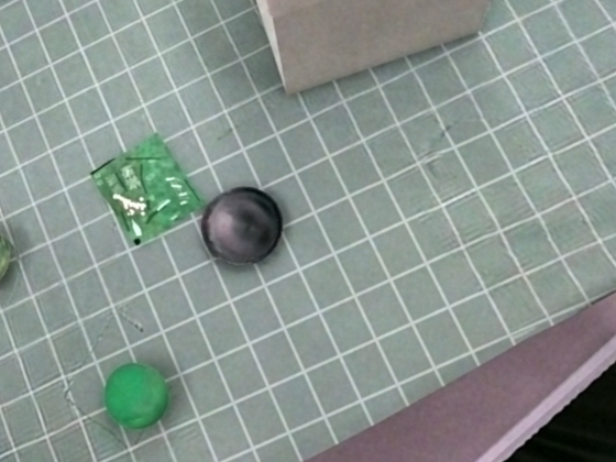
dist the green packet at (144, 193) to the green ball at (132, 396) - 0.222 meters
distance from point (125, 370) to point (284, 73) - 0.332 meters
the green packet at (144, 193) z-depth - 0.837 meters
